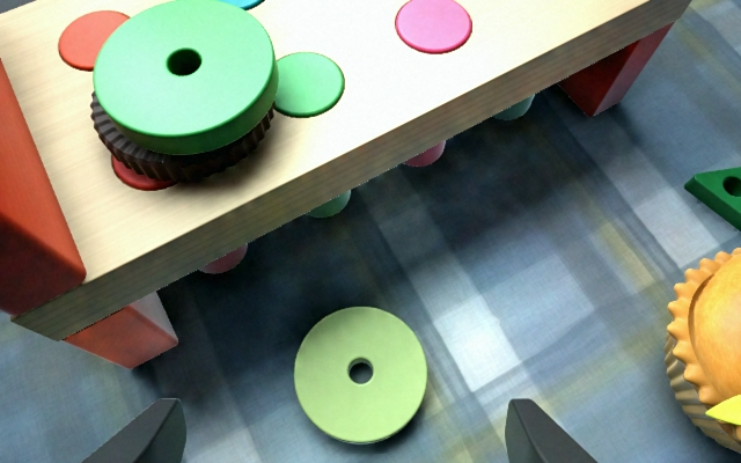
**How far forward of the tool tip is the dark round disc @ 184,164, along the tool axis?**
4.0 cm along the approach axis.

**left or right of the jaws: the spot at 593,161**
Right, that's it.

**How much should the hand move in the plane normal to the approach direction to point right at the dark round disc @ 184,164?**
Shift 3.9 cm to the left and 4.0 cm up.

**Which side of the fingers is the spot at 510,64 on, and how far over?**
4.4 cm to the right, roughly.

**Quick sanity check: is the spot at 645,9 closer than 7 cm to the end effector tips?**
no

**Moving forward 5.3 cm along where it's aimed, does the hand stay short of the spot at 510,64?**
yes

